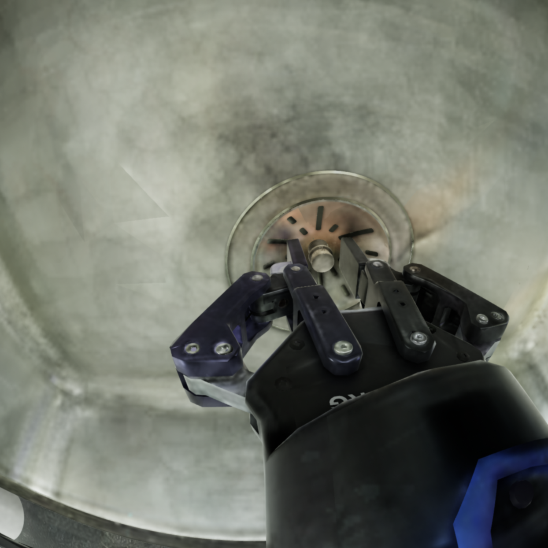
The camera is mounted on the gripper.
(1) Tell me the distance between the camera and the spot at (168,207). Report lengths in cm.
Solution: Approximately 13.2 cm
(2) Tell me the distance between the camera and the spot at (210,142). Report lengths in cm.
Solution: Approximately 11.4 cm
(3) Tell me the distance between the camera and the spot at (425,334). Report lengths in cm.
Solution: Approximately 7.8 cm
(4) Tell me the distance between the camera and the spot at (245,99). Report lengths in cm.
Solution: Approximately 10.3 cm
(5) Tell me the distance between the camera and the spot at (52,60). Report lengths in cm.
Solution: Approximately 7.5 cm
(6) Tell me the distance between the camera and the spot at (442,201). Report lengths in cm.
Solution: Approximately 13.6 cm
